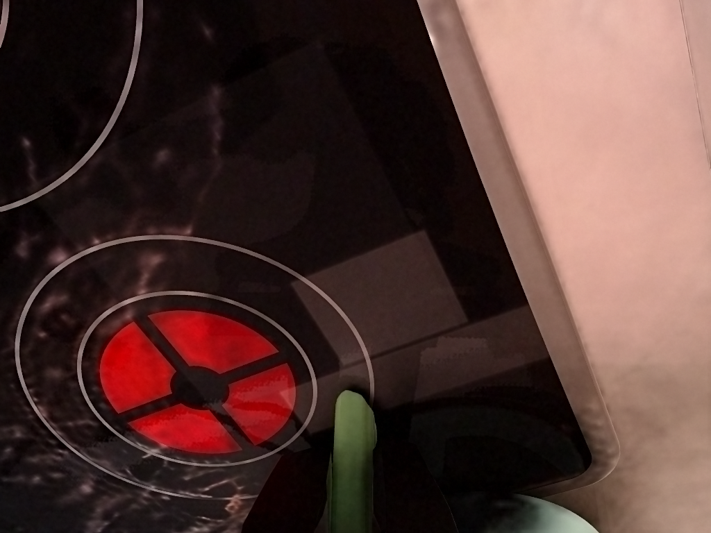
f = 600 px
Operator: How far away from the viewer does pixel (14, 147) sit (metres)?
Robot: Approx. 0.120 m
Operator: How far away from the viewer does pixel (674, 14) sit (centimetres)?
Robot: Approx. 10.9 cm
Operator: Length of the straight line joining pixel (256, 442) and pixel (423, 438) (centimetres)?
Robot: Approx. 4.6 cm
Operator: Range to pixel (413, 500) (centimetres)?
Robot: Approx. 13.0 cm
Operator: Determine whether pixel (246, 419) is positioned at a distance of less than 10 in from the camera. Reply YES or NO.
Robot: YES
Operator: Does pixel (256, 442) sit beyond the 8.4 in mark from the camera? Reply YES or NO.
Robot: NO
